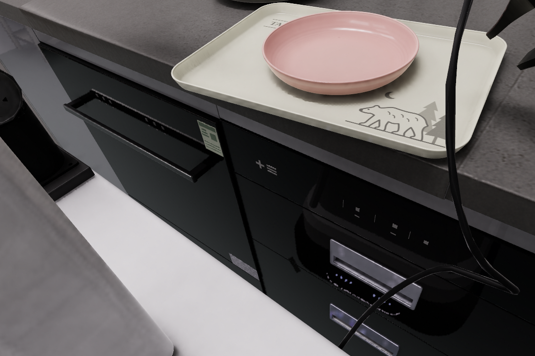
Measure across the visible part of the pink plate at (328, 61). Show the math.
Real span ≈ 19.7 cm
Opposite edges: (262, 53), (417, 53)
Apparent span = 417 − 262 = 155 px
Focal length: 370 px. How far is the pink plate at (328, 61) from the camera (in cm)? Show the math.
Distance = focal length × real span ÷ apparent span = 370 × 19.7 ÷ 155 = 47.0 cm
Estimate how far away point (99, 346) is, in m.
0.240
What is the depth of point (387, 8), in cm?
61.2
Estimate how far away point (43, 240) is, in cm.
17.8
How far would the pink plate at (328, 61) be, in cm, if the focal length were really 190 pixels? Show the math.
Distance = focal length × real span ÷ apparent span = 190 × 19.7 ÷ 155 = 24.1 cm
